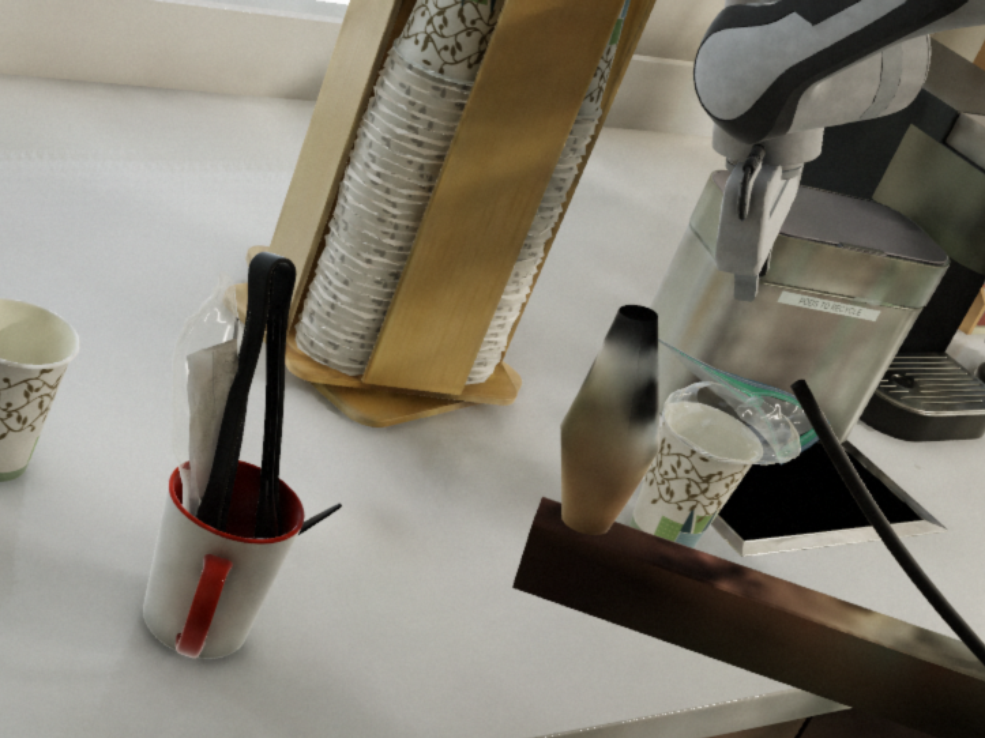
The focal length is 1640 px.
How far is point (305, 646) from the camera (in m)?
1.14
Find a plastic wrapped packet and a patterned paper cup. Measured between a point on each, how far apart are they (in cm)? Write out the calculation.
Plastic wrapped packet: pixel (205, 391), depth: about 105.5 cm
Patterned paper cup: pixel (17, 387), depth: about 112.9 cm
Offset in the image plane: about 13.7 cm
Depth offset = 112.9 - 105.5 = 7.4 cm
Straight-line distance = sqrt(offset in the image plane^2 + depth offset^2) = sqrt(13.7^2 + 7.4^2) = 15.6 cm
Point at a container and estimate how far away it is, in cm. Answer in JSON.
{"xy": [684, 407], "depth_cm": 134.2}
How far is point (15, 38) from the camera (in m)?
1.78
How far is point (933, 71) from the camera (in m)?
1.75
